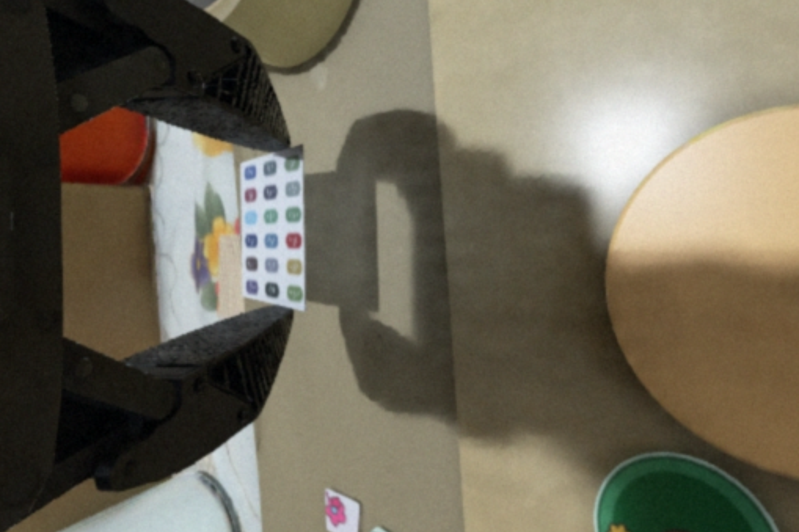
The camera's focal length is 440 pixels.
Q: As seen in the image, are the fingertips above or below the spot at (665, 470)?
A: Above.
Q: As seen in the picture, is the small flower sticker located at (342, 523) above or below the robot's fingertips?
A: Below.
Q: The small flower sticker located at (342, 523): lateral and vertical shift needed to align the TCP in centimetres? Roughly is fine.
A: Right by 2cm and down by 14cm.
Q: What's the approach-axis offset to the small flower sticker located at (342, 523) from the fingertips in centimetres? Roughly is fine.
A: 2cm.
